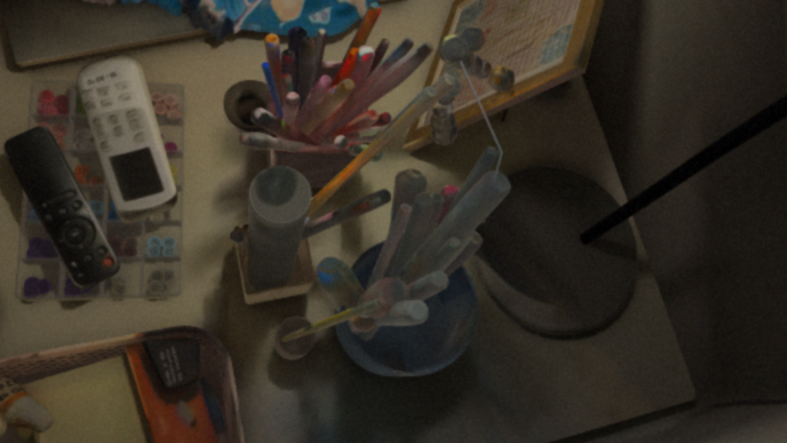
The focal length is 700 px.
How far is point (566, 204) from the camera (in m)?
0.668
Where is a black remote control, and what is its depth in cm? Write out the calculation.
Pixel: (83, 232)
Opposite edges: (22, 132), (101, 281)
Span in the image = sqrt((101 - 22)^2 + (281 - 132)^2) = 169 px
Real span: about 14.1 cm
Distance from the camera = focal length * real span / span in the image = 700 * 14.1 / 169 = 58.4 cm
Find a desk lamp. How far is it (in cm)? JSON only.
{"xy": [547, 247], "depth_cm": 65.0}
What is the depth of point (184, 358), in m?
0.549
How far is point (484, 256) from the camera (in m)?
0.641
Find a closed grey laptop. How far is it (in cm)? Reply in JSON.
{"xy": [50, 31], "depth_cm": 61.7}
